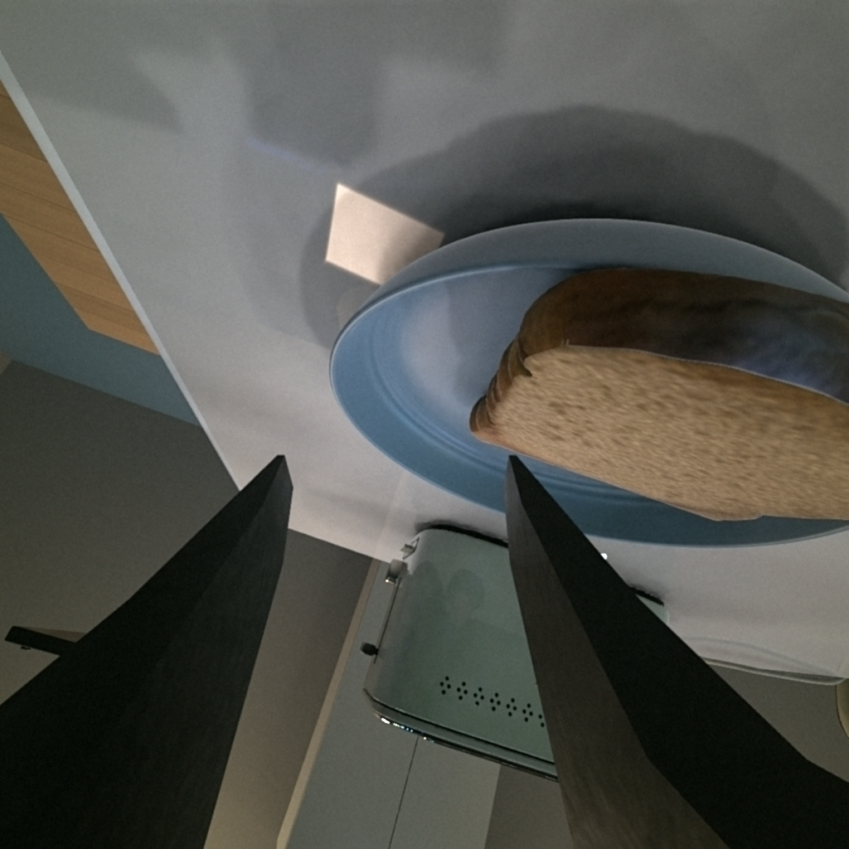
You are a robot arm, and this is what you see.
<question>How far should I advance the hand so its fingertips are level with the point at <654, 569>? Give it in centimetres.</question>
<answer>16.6</answer>
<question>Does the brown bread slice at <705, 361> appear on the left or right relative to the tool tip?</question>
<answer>right</answer>
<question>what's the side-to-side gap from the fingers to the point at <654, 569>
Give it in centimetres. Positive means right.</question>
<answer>20.5</answer>
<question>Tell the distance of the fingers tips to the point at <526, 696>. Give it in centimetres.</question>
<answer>40.6</answer>
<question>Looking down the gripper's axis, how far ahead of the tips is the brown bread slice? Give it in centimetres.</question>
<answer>0.7</answer>
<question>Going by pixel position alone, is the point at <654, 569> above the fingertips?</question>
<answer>no</answer>
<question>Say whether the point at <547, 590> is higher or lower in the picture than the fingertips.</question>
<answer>lower</answer>
